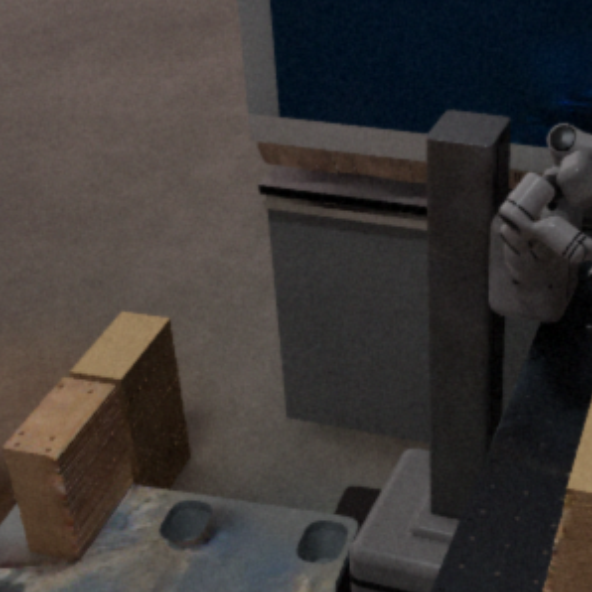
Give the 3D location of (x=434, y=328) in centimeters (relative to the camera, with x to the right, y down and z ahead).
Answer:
(34.1, 8.1, 301.6)

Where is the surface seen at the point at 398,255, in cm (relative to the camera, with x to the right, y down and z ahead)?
(31.9, -12.7, 381.7)

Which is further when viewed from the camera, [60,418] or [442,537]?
[60,418]

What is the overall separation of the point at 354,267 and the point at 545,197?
1.600 m

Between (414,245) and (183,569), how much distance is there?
3.904 feet

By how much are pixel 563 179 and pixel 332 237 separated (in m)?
1.264

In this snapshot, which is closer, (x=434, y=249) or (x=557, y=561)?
(x=557, y=561)

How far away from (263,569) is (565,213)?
1.385 m

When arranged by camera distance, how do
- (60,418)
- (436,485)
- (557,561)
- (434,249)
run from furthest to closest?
1. (60,418)
2. (436,485)
3. (434,249)
4. (557,561)

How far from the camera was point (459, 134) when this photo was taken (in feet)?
9.069

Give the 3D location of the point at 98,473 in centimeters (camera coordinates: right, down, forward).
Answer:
(-56.8, 51.5, 359.2)

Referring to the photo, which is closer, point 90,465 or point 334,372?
point 90,465

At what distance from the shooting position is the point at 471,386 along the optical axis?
120.44 inches

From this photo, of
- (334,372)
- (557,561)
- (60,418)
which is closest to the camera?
(557,561)

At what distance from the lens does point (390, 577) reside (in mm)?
3295

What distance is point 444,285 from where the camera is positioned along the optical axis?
9.638ft

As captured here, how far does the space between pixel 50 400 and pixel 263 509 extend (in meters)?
0.699

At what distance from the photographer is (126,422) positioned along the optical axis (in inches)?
146.69

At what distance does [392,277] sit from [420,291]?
0.098 metres

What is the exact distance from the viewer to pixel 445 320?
2989 millimetres

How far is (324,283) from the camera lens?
3980mm

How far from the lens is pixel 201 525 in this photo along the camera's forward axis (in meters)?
3.776

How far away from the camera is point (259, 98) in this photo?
3.636 metres
